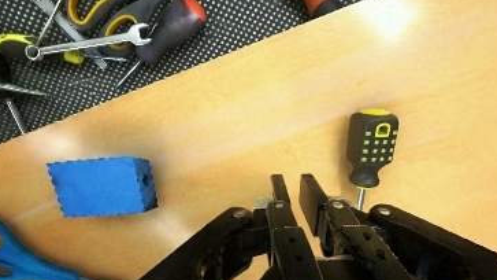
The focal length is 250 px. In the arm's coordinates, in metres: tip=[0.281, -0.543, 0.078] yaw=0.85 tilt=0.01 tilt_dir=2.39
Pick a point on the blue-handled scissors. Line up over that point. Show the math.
Blue-handled scissors: pixel (17, 254)
Going straight down, the gripper lands at: (279, 161)
Gap right in the image ≈ -0.237 m
Gap up in the image ≈ -0.082 m
Image right, in the arm's axes = (cos(yaw), sin(yaw)) = (cos(0.85), sin(0.85)) = (0.660, 0.751)
Image up, in the arm's axes = (-sin(yaw), cos(yaw)) = (-0.751, 0.660)
Move = gap right × image right + gap up × image up = -0.237 × (0.660, 0.751) + (-0.082) × (-0.751, 0.660) = (-0.095, -0.232) m
Target = tip + move = (0.281, -0.543) + (-0.095, -0.232) = (0.186, -0.775) m
Distance to move = √((-0.095)² + (-0.232)²) = 0.251 m
Already lined up (within 0.02 m)? 0.251 ≥ 0.02, so no
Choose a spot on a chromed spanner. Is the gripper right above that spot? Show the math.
Chromed spanner: pixel (84, 44)
Going straight down, the gripper lands at: (279, 161)
Gap right in the image ≈ -0.191 m
Gap up in the image ≈ 0.097 m
Image right, in the arm's axes = (cos(yaw), sin(yaw)) = (cos(0.85), sin(0.85)) = (0.660, 0.751)
Image up, in the arm's axes = (-sin(yaw), cos(yaw)) = (-0.751, 0.660)
Move = gap right × image right + gap up × image up = -0.191 × (0.660, 0.751) + 0.097 × (-0.751, 0.660) = (-0.199, -0.079) m
Target = tip + move = (0.281, -0.543) + (-0.199, -0.079) = (0.082, -0.622) m
Distance to move = √((-0.199)² + (-0.079)²) = 0.214 m
Lined up (within 0.02 m)? 0.214 ≥ 0.02, so no
